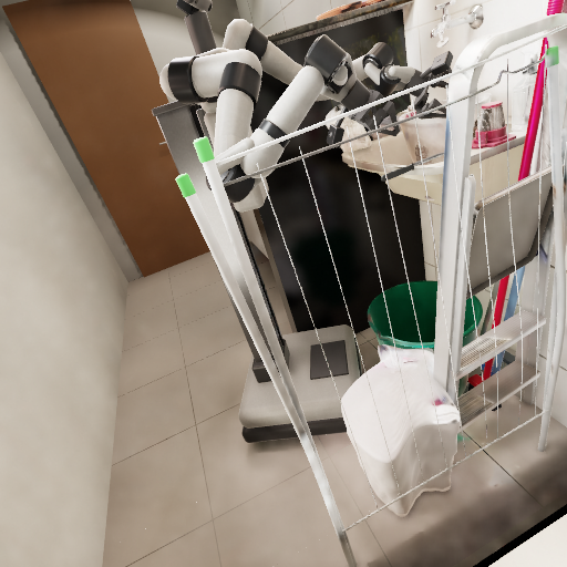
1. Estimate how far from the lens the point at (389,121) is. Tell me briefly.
I'd say 1.411 m.
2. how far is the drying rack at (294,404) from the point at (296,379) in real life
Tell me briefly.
~0.724 m
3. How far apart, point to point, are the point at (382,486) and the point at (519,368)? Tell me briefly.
Around 0.602 m, point to point.
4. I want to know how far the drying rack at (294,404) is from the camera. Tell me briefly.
Roughly 0.701 m from the viewpoint.
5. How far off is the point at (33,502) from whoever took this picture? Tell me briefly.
It's about 1.002 m away.
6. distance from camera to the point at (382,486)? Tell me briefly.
Looks like 0.996 m.
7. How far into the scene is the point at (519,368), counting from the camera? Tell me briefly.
I'd say 1.173 m.
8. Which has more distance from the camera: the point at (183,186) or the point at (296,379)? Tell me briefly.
The point at (296,379) is further.
